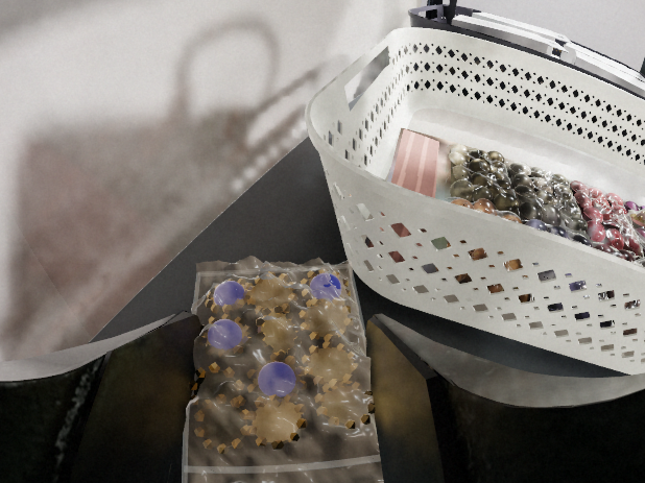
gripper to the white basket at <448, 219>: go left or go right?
right
